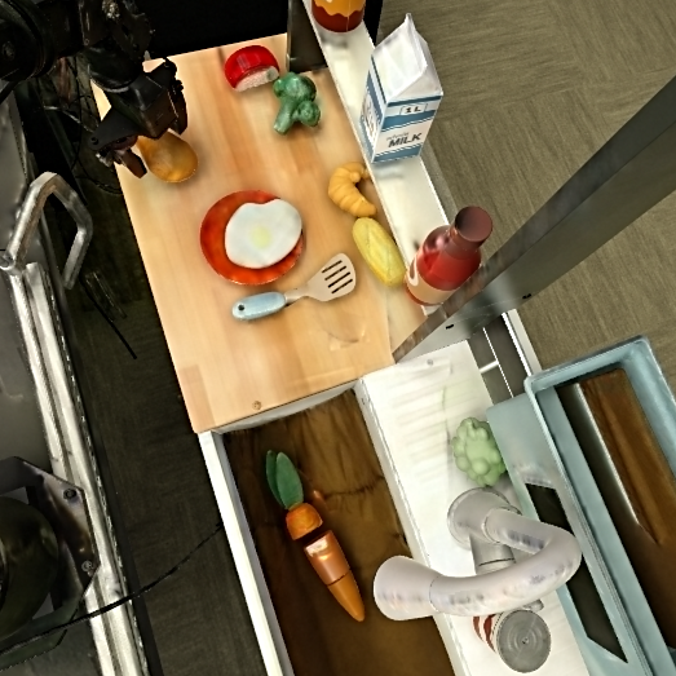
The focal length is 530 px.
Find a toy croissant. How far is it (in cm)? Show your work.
Pixel: (352, 199)
Opposite edges: (345, 163), (355, 215)
Size in the image = √((355 − 345)² + (215 − 163)²) = 53 px
True size ≈ 5.3 cm
Distance = focal length × true size / size in the image = 530 × 5.3 / 53 = 53.0 cm
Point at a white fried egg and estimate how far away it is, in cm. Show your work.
Pixel: (261, 241)
Opposite edges: (224, 239), (300, 229)
Size in the image = √((300 − 224)² + (239 − 229)²) = 77 px
True size ≈ 7.2 cm
Distance = focal length × true size / size in the image = 530 × 7.2 / 77 = 49.6 cm
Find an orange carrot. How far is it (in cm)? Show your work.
Pixel: (279, 485)
Opposite edges: (267, 451), (308, 532)
Size in the image = √((308 − 267)² + (532 − 451)²) = 91 px
True size ≈ 9.5 cm
Distance = focal length × true size / size in the image = 530 × 9.5 / 91 = 55.3 cm
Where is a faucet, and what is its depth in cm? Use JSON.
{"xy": [531, 575], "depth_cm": 27.5}
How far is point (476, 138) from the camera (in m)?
1.243
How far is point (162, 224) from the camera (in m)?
0.512
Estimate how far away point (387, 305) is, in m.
0.523
